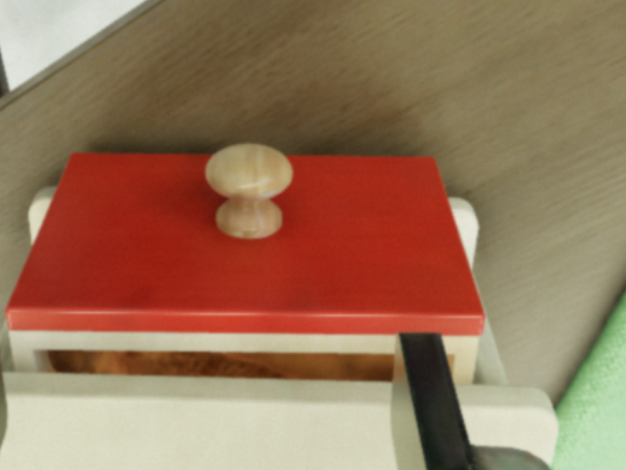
**Question:** Say how far the point at (513, 122) is from the drawer at (107, 282). Use m.
**Answer:** About 0.145 meters

**Question:** For this image, determine the depth of the point at (62, 254). Use m.
**Answer:** About 0.250 meters

**Question:** Quick check: how far is the point at (357, 242) from the point at (236, 374), in m?
**Answer:** About 0.054 meters

**Question:** Which has the larger distance to the camera, the point at (157, 191) or the drawer at (107, 282)?
**Answer:** The point at (157, 191)

**Question:** If you measured straight from the point at (92, 282) to the point at (157, 191) with a ruler, what would you get, in m?
**Answer:** About 0.050 meters

